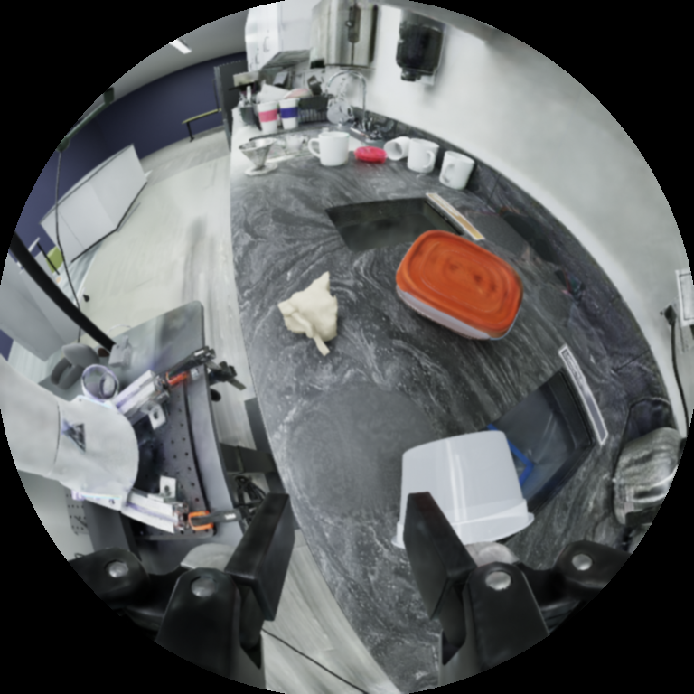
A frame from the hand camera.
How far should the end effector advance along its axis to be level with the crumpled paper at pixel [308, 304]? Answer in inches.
~7.4 inches

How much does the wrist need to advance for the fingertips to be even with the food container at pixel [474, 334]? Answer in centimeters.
~17.0 centimeters

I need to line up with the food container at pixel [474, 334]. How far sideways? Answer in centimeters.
right by 13.8 centimeters

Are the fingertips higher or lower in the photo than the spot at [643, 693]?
higher

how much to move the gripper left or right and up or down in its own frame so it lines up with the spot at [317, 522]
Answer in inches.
left by 1.1 inches, then down by 4.2 inches

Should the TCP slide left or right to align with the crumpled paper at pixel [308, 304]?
left

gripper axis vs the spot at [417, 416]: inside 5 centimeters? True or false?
false

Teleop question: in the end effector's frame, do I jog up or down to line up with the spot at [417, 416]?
down

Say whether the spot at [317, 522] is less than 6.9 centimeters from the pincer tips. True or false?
false

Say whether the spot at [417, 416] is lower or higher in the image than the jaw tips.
higher

